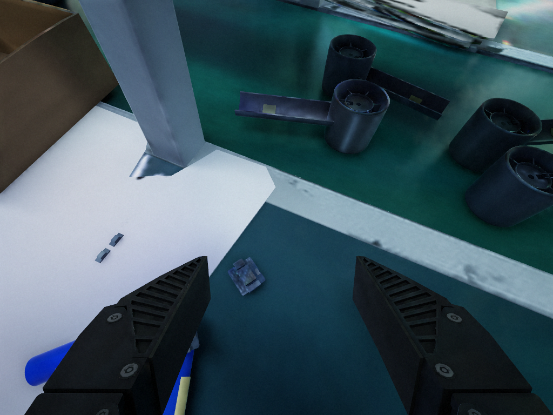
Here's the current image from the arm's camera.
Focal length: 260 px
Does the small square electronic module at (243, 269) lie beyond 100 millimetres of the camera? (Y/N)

Y

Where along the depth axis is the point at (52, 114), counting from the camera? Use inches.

The point at (52, 114) appears at a camera distance of 11.1 inches.

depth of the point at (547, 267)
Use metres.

The range from the camera to the point at (547, 267) is 0.255 metres.

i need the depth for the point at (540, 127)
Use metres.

Along the camera's viewing axis, the point at (540, 127) is 0.268 metres out.

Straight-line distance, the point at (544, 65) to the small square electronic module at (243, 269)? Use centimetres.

A string stretched from the point at (544, 65) to the small square electronic module at (243, 269) would measure 62.1 centimetres.

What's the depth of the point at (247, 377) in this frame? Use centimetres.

The estimated depth of the point at (247, 377) from the camera is 18.9 centimetres.

